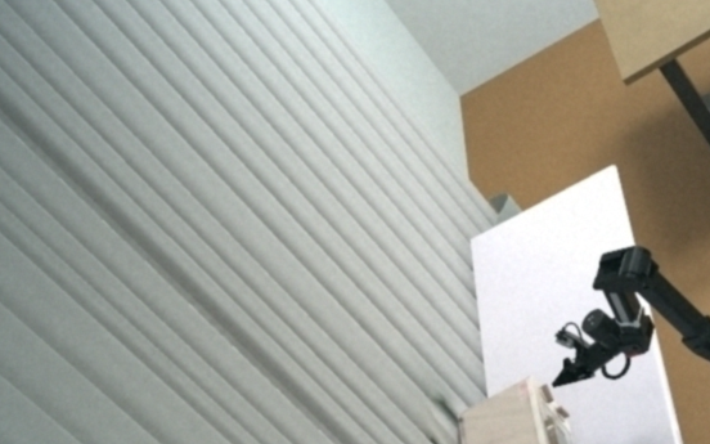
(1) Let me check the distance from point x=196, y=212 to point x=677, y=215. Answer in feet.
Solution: 8.4 feet
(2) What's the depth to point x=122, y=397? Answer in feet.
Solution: 8.3 feet
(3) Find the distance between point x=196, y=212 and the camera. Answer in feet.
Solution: 10.0 feet
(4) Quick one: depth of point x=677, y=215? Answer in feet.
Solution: 17.0 feet
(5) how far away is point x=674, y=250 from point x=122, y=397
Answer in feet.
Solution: 9.7 feet
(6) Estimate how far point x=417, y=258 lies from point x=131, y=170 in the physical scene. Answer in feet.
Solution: 4.3 feet
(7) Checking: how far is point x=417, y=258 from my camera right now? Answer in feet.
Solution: 13.4 feet
